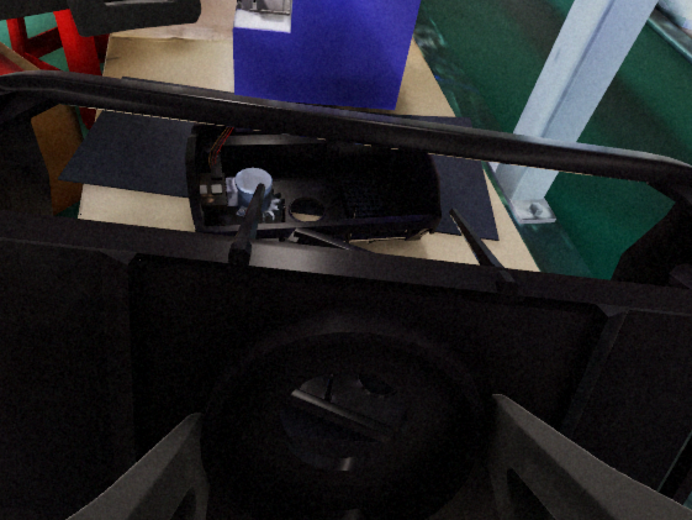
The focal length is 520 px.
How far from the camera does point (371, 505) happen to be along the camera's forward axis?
126mm

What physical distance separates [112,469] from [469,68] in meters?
0.662

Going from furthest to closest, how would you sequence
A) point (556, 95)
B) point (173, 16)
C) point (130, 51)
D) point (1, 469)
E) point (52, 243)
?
point (130, 51) > point (556, 95) > point (173, 16) > point (1, 469) > point (52, 243)

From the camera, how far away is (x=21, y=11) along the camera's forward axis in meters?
0.203

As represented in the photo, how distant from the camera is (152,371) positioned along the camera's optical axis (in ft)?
0.349

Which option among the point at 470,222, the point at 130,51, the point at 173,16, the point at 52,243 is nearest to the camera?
the point at 52,243

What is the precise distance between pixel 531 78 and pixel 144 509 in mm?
711

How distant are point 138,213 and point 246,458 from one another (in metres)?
0.356

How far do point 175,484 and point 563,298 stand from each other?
8.2cm

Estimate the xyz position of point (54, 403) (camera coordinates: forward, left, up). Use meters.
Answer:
(0.108, 0.062, -0.031)

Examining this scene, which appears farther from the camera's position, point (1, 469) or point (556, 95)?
point (556, 95)

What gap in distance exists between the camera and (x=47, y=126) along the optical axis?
1223mm

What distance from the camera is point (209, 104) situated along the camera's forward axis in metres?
0.122

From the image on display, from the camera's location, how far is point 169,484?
0.086 meters

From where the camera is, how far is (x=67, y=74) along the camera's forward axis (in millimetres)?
121

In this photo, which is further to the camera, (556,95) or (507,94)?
(507,94)

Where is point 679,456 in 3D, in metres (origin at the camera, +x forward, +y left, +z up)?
(0.130, -0.083, -0.049)

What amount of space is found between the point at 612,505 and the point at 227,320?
7.1 cm

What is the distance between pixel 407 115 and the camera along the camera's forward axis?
574 millimetres

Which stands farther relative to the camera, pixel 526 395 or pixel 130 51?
pixel 130 51

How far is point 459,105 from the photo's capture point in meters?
0.607

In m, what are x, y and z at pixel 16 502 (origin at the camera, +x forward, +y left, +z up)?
(0.120, 0.078, -0.058)
